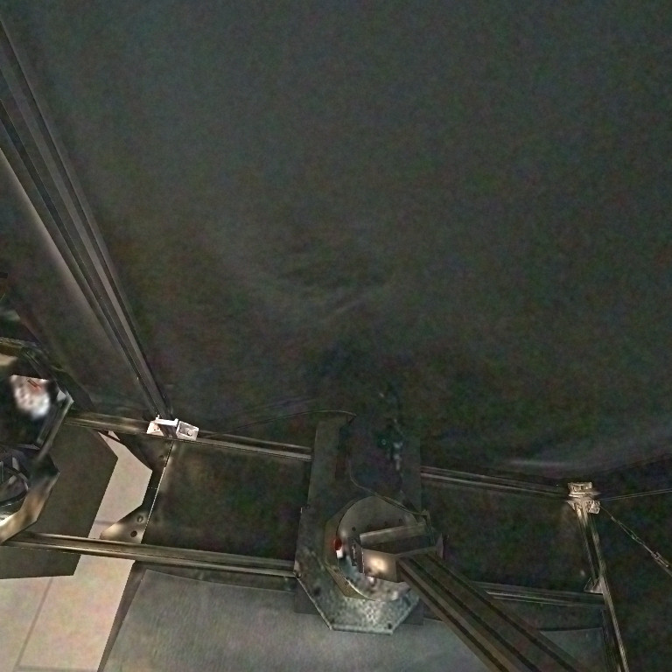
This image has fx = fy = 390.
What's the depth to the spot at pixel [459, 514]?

Estimated at 26.3in.

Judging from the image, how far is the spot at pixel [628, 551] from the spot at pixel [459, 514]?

roughly 10.6in

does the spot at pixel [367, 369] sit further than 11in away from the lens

yep

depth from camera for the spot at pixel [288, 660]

That's 20.4in.

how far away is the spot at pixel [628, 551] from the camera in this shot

Its depth is about 24.8in.

